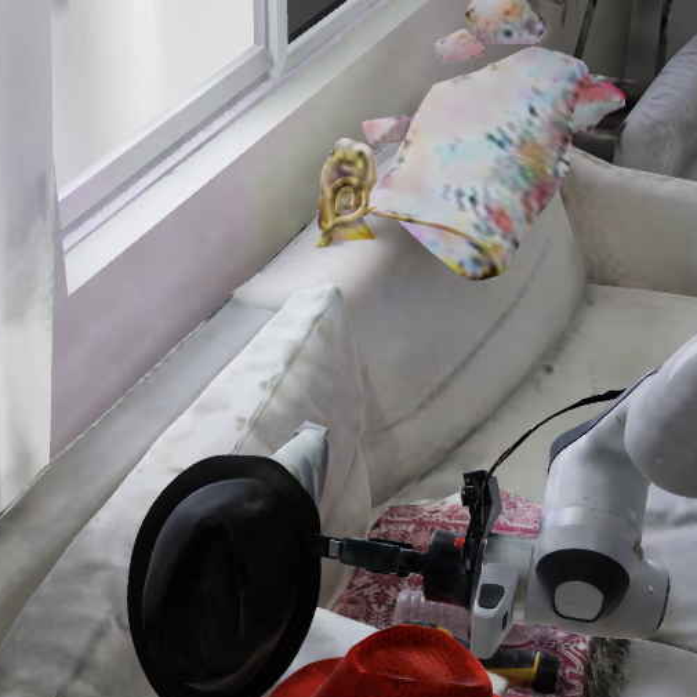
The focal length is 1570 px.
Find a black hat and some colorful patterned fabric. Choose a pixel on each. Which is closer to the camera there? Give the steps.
Black hat: at (192, 632), depth ≈ 156.5 cm
Colorful patterned fabric: at (467, 155), depth ≈ 250.8 cm
Depths: 156.5 < 250.8
Answer: black hat
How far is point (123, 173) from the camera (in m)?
2.328
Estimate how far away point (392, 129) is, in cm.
263.2
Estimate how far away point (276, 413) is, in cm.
206.0
